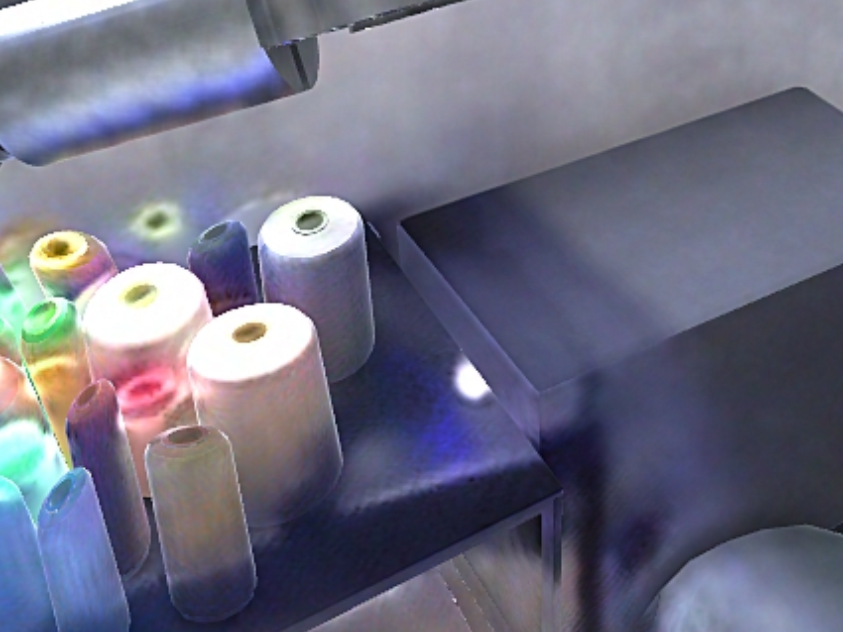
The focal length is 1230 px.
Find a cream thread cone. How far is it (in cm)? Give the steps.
Pixel: (264, 407)
Endpoints: (242, 307), (287, 520)
Size in the image = √((287 − 242)² + (520 − 307)²) = 218 px
Actual size ≈ 10.9 cm
Depth = focal length × actual size ÷ size in the image = 1230 × 10.9 ÷ 218 = 61.5 cm
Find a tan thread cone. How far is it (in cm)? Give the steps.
Pixel: (199, 482)
Endpoints: (158, 531), (243, 515)
Size in the image = √((243 − 158)² + (531 − 515)²) = 86 px
Actual size ≈ 3.7 cm
Depth = focal length × actual size ÷ size in the image = 1230 × 3.7 ÷ 86 = 52.9 cm
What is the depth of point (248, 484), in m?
0.60
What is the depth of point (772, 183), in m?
0.90
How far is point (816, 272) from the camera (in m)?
0.81
